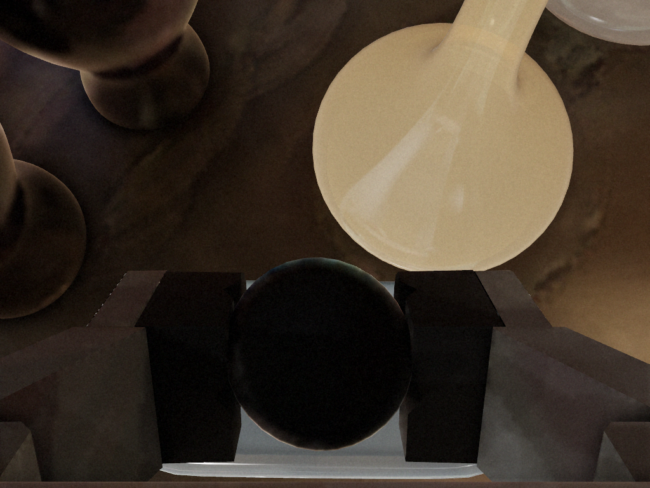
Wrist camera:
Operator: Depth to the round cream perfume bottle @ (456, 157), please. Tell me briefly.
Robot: Somewhere near 5.8 in.
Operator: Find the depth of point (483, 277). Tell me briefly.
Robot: It's roughly 2.9 in from the lens.
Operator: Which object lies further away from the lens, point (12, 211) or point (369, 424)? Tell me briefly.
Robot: It's point (12, 211).
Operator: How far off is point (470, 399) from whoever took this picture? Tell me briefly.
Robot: The camera is 2.6 in from point (470, 399).
